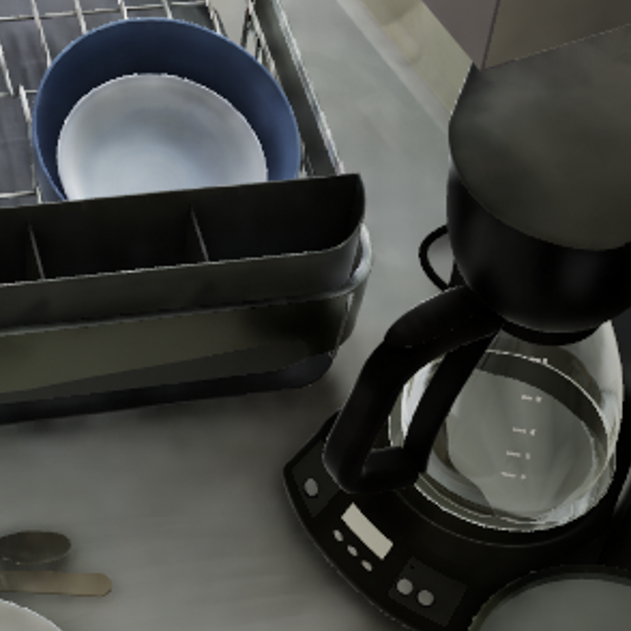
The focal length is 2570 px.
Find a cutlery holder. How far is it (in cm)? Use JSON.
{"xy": [33, 262], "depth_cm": 148.0}
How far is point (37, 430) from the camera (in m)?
1.56
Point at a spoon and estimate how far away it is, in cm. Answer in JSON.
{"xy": [33, 544], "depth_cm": 150.2}
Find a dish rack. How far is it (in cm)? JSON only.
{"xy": [121, 338], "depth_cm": 148.7}
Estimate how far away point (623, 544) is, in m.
1.51
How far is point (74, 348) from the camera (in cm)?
148.5
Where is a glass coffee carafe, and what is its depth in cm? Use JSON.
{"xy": [481, 402], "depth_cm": 144.7}
